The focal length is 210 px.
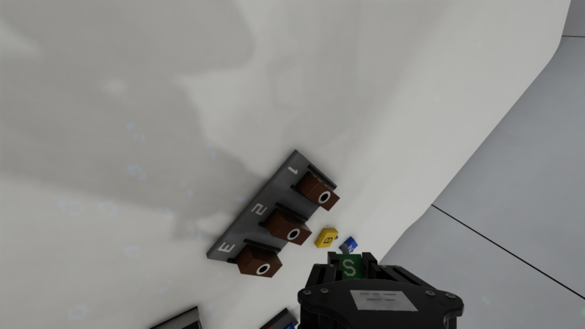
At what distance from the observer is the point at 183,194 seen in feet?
0.502

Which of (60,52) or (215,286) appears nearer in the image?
(60,52)

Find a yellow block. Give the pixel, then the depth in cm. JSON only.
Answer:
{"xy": [323, 242], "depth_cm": 27.5}

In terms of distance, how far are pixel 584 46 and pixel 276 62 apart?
611 millimetres

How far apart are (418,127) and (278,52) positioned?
0.734 feet

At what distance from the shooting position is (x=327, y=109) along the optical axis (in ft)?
0.603

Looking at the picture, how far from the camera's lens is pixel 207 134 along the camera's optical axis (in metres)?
0.141

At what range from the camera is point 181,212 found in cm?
15.9

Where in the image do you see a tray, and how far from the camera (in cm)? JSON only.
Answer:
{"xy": [265, 201], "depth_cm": 18.9}

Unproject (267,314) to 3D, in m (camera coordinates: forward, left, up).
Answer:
(0.314, 0.037, -0.221)

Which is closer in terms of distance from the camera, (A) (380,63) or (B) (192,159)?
(B) (192,159)

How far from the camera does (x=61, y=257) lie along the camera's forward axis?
5.19 inches

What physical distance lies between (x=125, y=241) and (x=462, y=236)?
1.745 ft

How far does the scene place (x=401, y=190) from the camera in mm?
346

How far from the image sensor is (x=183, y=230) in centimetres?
16.8

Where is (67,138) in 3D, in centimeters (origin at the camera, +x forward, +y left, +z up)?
(10.6, 11.3, 1.3)

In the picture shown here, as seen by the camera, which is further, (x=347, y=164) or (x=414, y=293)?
(x=347, y=164)

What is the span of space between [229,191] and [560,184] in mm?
532

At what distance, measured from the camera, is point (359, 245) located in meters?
0.367
